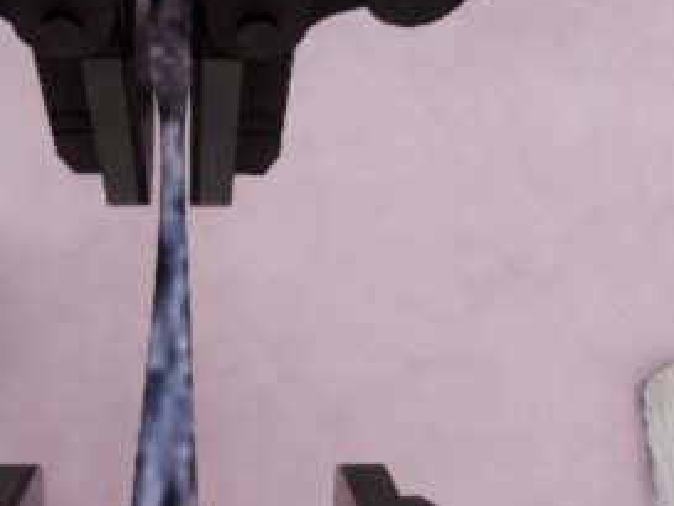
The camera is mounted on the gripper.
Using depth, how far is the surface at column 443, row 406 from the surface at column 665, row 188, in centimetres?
8.8 cm
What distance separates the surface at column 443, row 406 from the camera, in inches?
10.7 in
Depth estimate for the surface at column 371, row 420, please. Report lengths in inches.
10.5 in
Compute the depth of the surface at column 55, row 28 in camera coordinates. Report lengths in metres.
0.115 m
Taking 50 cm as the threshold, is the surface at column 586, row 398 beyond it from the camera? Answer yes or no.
no
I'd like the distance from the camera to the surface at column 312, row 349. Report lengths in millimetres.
269 mm
